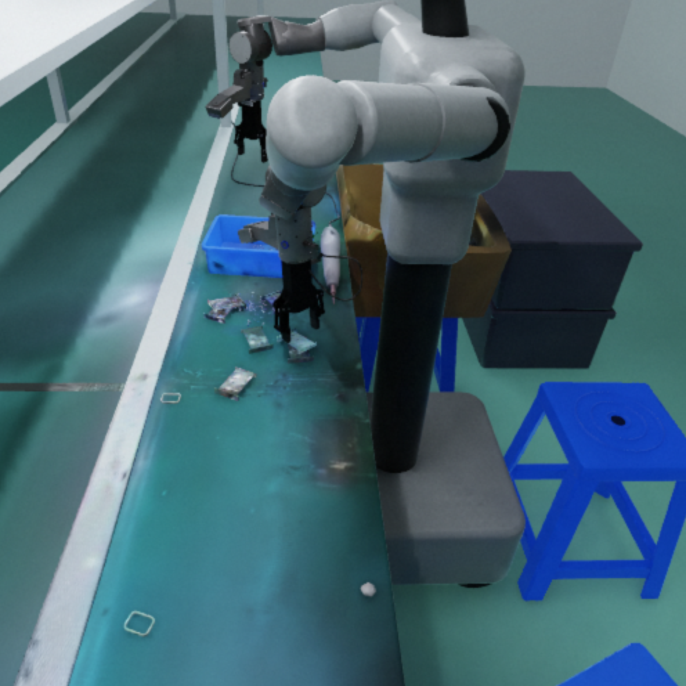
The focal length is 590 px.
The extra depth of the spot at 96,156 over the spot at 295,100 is 1227 mm.
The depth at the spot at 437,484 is 1451 mm.
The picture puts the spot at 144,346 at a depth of 1033 mm.
